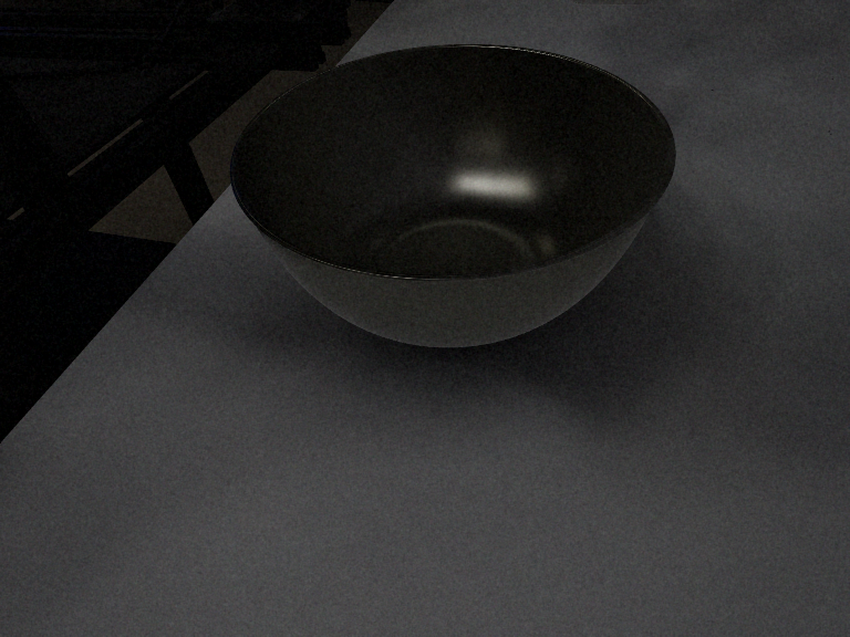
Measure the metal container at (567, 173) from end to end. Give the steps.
Actual size ≈ 20.9 cm
Opposite edges: (234, 195), (662, 195)
Size in the image = 662 - 234 = 428 px
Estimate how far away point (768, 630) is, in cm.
20.2
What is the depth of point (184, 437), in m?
0.27
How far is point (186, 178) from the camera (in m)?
0.76
